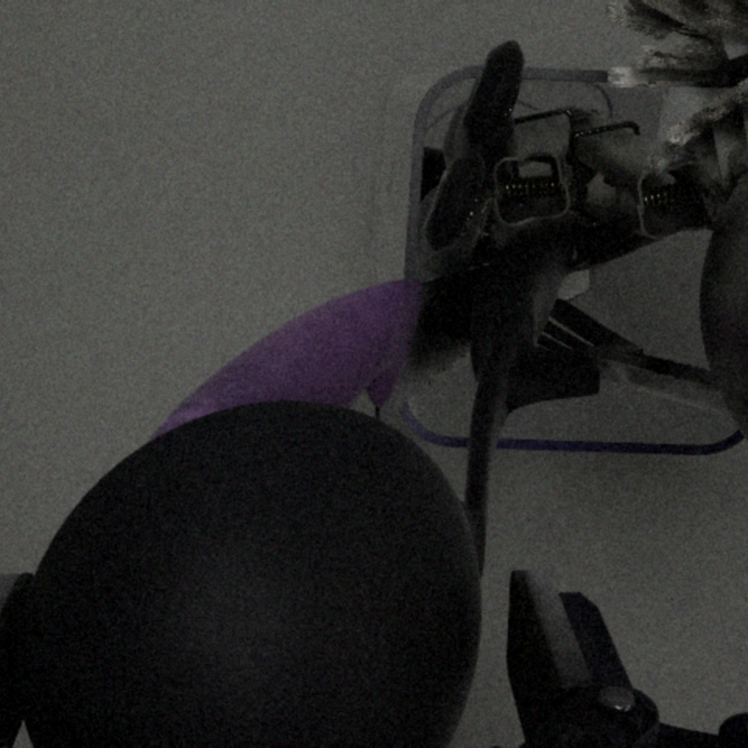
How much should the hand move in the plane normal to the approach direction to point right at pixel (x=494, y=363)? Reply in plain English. It's 2.1 in to the right and 0.7 in up in the gripper's frame.
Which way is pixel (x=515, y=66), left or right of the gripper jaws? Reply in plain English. Going by the photo, right.
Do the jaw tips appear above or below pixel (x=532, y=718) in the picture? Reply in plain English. The jaw tips appear above pixel (x=532, y=718) in the picture.
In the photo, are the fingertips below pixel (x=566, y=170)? Yes.
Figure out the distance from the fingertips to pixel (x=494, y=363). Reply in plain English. 4.0 in, roughly.
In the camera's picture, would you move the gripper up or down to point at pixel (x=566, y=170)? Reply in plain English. Direction: up.
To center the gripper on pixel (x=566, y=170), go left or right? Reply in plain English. I'd say right.
